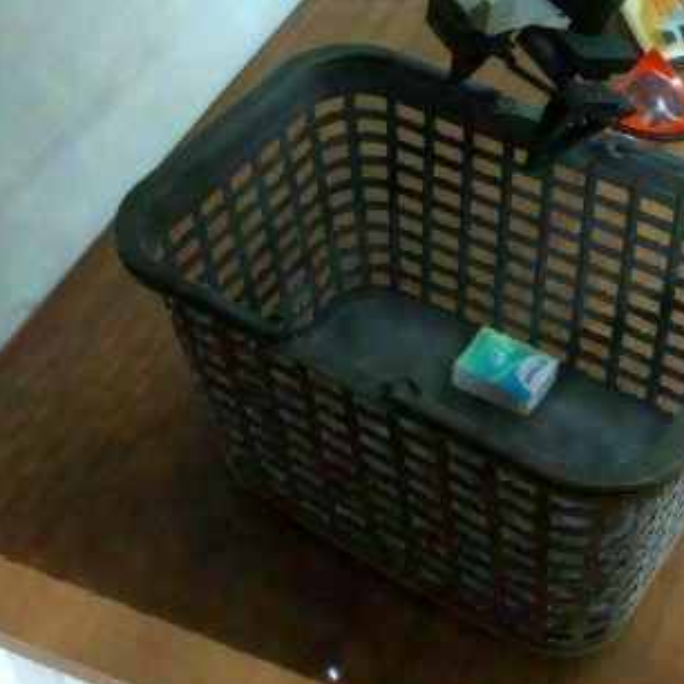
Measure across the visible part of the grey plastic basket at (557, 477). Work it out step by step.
True size ≈ 35.8 cm
Edges: (320, 534), (531, 105)
Apparent size = √((531 - 320)² + (534 - 105)²) = 478 px
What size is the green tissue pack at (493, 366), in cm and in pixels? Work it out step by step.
True size ≈ 7.5 cm
Edges: (462, 353), (547, 390)
Apparent size = √((547 - 462)² + (390 - 353)²) = 93 px
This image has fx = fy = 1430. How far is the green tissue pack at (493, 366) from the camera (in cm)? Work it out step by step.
Distance = focal length × true size / apparent size = 1430 × 7.5 / 93 = 115.3 cm
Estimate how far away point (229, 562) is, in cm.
110.3
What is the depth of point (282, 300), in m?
1.188
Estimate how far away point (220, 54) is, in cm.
154.2
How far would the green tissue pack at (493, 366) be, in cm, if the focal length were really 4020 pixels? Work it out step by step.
Distance = focal length × true size / apparent size = 4020 × 7.5 / 93 = 324.2 cm
